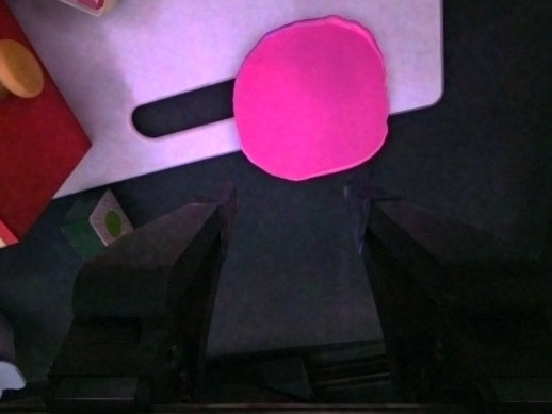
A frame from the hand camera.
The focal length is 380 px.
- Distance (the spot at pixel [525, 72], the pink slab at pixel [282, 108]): 5in.
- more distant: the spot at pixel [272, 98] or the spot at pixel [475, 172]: The spot at pixel [475, 172].
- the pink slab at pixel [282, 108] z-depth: 8in.
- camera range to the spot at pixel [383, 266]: 5in.
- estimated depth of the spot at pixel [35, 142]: 7in.
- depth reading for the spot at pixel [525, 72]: 9in.
